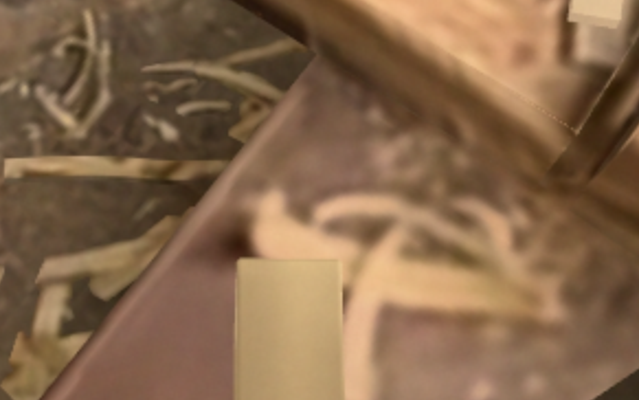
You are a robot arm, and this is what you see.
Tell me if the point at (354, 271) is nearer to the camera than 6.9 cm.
Nope.
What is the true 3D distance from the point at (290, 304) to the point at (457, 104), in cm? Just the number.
3.8
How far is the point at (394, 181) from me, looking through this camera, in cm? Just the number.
12.1
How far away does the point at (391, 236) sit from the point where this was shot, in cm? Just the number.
11.9
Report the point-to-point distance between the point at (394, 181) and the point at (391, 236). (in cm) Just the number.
0.6
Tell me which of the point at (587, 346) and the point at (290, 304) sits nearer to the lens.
point at (290, 304)
